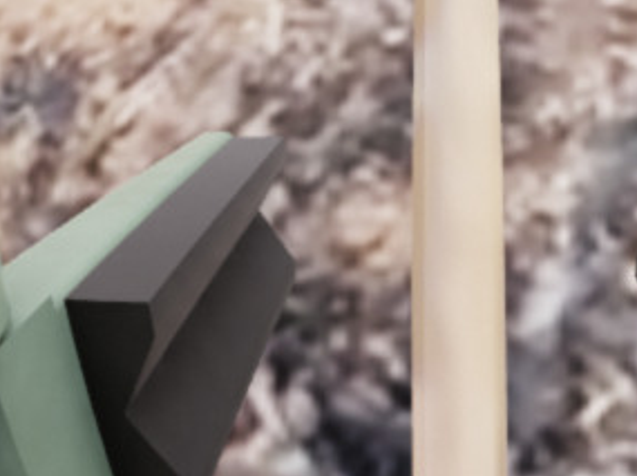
Input: Is the spot at pixel x=432, y=132 less than 21 cm away from where the picture was taken? Reply YES or NO.
Output: YES
Input: From where this photo was taken, how far away is the spot at pixel x=246, y=155 (centimeters)?
Output: about 9.1 cm
Input: Determine the distance from the spot at pixel x=452, y=148 to the spot at pixel x=246, y=155. Report lengths in centimeters.
Output: about 4.1 cm
Input: From where this photo was taken, how far away is the spot at pixel x=452, y=148 (centimeters)?
Output: about 11.7 cm
Input: Of the two, the spot at pixel x=179, y=213 and the spot at pixel x=439, y=363, which is closest to the camera?
Output: the spot at pixel x=179, y=213
Input: The spot at pixel x=457, y=65 and the spot at pixel x=175, y=439: which is further from the camera?
Output: the spot at pixel x=457, y=65
Input: Judging from the image, how far is the spot at pixel x=432, y=132 from the spot at pixel x=457, y=65 (centimeters)?
Output: about 1.3 cm
